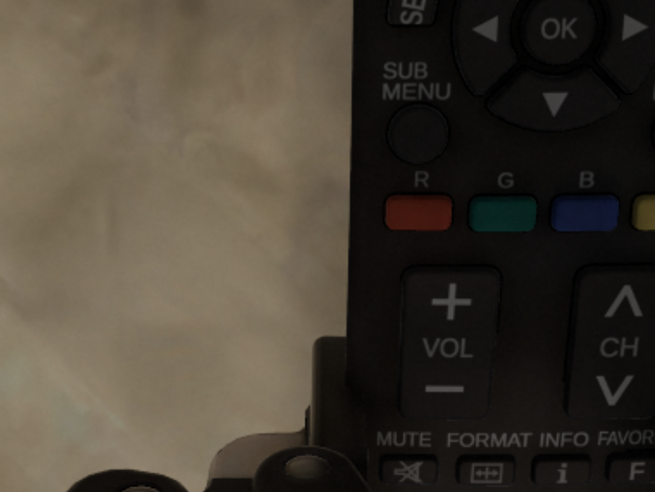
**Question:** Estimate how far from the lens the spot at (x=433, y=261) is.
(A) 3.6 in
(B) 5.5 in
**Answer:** B

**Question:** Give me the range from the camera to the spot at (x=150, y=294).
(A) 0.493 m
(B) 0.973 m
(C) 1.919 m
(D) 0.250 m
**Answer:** D

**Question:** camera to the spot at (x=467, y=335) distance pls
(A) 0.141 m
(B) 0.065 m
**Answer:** A

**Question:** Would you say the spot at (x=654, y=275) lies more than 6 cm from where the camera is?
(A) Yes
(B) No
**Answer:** A

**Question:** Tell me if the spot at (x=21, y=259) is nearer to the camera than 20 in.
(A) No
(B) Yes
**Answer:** B

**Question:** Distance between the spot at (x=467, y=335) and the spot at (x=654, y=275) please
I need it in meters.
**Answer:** 0.025 m

